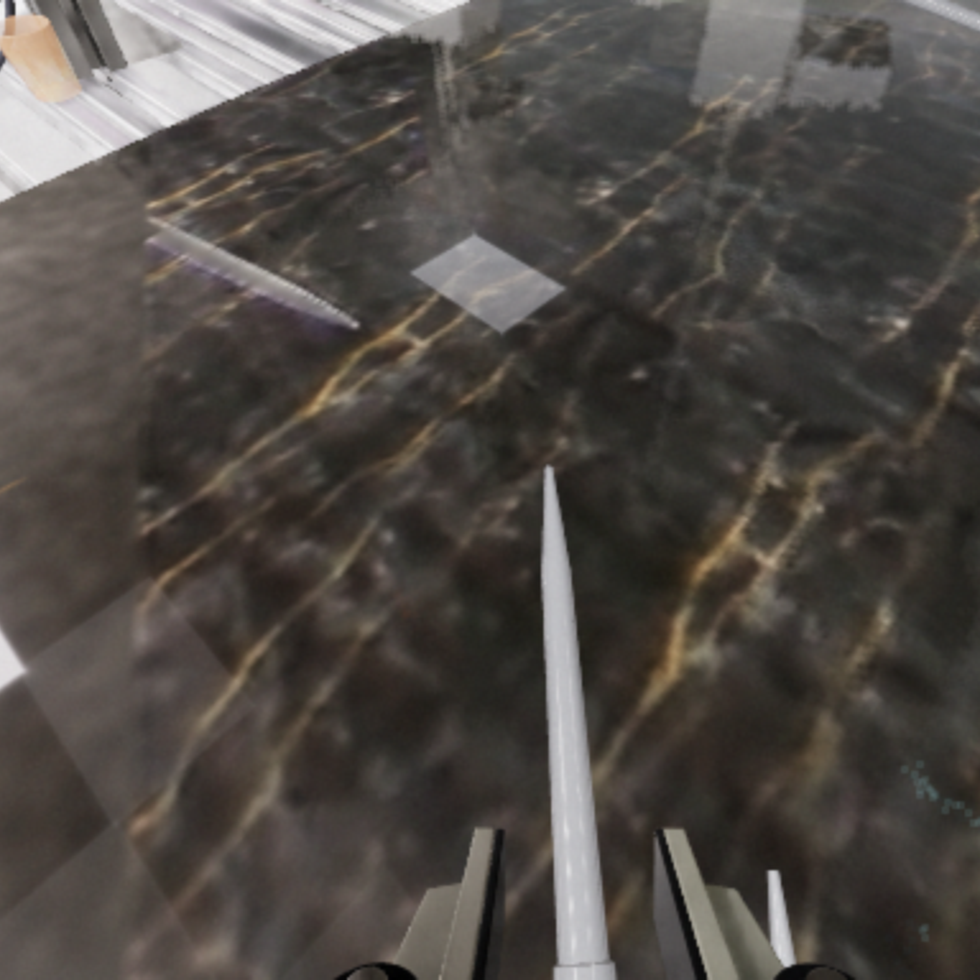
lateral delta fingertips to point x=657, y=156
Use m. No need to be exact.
Something like 0.05m right.
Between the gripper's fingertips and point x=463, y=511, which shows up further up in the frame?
In the frame, point x=463, y=511 appears further up.
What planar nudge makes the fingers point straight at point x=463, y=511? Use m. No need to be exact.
About 0.03m left and 0.06m up.
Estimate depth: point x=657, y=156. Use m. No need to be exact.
Approximately 0.31m.
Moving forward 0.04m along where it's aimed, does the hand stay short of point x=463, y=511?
Yes
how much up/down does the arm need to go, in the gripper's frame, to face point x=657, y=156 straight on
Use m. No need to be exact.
Offset is 0.23m up.
